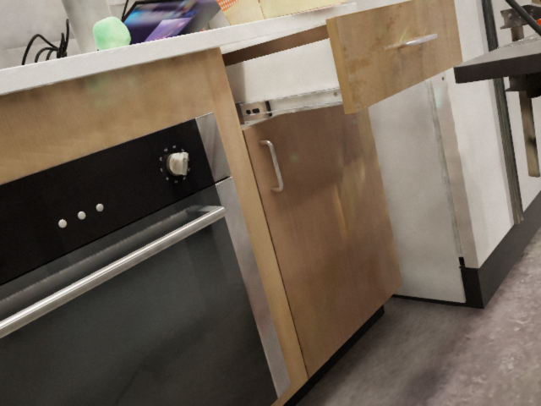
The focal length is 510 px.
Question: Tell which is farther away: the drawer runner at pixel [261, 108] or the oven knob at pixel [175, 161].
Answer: the drawer runner

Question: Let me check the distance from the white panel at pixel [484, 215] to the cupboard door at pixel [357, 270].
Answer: 41 centimetres

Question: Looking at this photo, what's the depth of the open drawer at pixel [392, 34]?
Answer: 91 centimetres

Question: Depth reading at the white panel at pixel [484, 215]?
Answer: 142 centimetres

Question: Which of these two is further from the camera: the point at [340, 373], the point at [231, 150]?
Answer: the point at [340, 373]

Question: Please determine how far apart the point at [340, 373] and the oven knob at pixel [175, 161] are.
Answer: 78 centimetres

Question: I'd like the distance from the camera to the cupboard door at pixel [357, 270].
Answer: 130 centimetres

